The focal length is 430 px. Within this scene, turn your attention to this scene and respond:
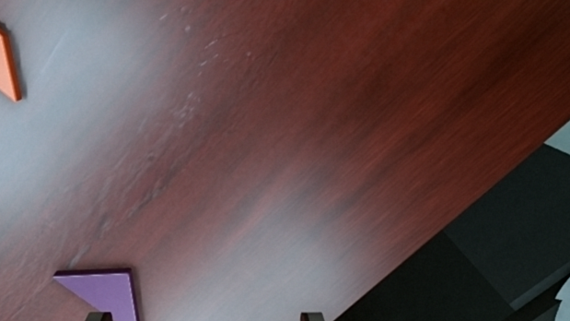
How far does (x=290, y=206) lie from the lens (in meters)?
0.353

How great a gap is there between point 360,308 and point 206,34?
0.613m

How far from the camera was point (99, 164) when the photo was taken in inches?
12.91

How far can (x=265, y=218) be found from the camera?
354mm

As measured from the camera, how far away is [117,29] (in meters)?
0.298

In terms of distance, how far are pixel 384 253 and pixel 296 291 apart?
0.268 ft

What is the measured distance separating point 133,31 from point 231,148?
11.0 centimetres

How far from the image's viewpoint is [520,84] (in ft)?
1.105

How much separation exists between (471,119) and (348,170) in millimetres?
95

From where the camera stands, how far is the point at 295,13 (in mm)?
306

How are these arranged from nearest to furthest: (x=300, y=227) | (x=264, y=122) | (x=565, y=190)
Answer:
(x=264, y=122) → (x=300, y=227) → (x=565, y=190)

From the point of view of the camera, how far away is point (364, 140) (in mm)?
340

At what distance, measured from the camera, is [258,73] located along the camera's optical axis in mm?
317

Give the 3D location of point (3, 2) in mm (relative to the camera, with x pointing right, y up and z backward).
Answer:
(-198, 111, -285)

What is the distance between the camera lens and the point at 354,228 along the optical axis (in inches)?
14.32

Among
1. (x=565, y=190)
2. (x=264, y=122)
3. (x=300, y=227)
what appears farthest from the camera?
(x=565, y=190)

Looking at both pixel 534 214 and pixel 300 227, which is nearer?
pixel 300 227

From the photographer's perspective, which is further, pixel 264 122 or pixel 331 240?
pixel 331 240

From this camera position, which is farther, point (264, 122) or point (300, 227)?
point (300, 227)

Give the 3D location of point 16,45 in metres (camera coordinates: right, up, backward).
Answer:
(-0.195, 0.083, -0.294)

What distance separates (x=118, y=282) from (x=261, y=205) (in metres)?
0.139

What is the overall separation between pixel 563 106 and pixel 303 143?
18.7cm

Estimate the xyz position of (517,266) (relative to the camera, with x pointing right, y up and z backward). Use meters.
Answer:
(0.207, -0.097, -0.424)
